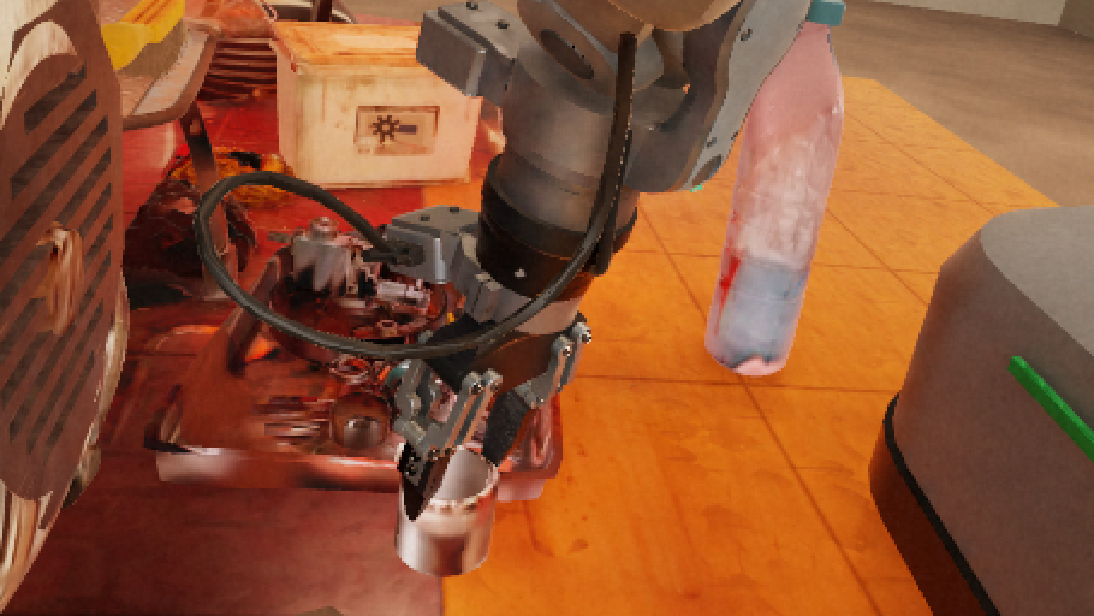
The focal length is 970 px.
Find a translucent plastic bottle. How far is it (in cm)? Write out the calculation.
Position in the image: (794, 109)
Edges: (735, 176), (829, 194)
Size in the image = √((829 - 735)² + (194 - 176)²) = 96 px
True size ≈ 8.0 cm
Depth = focal length × true size / size in the image = 970 × 8.0 / 96 = 80.8 cm
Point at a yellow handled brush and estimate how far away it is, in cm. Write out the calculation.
Position in the image: (150, 39)
Edges: (132, 8), (172, 69)
Size in the image = √((172 - 132)² + (69 - 8)²) = 73 px
True size ≈ 4.6 cm
Depth = focal length × true size / size in the image = 970 × 4.6 / 73 = 61.1 cm
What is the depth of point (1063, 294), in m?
0.531
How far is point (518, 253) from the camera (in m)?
0.409
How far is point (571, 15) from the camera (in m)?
0.338
